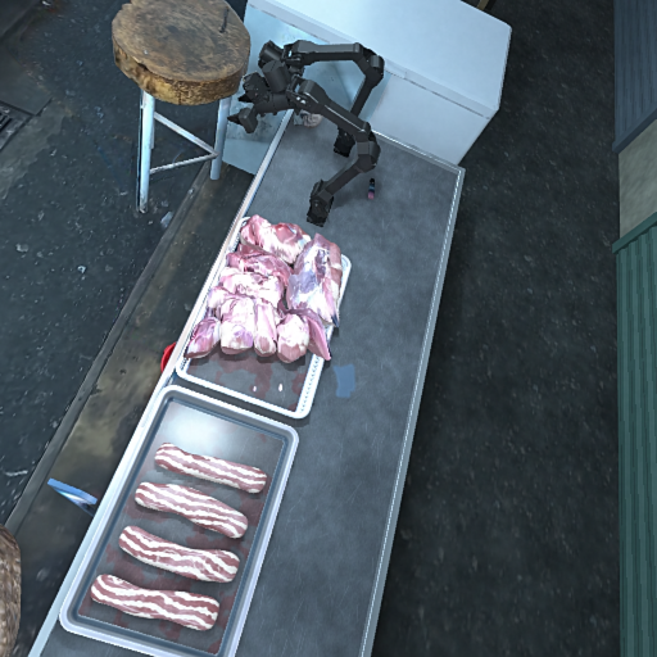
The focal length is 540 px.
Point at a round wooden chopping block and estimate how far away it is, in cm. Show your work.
Position in the image: (196, 34)
Endpoints: (112, 52), (250, 52)
Apparent size = 250 - 112 = 138 px
Real size ~ 49.9 cm
Distance = focal length * real size / apparent size = 540 * 49.9 / 138 = 195.3 cm
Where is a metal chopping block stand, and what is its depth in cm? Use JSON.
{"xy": [141, 207], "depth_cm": 259.7}
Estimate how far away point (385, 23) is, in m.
2.23
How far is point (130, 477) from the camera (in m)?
1.36
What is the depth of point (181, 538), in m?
1.35
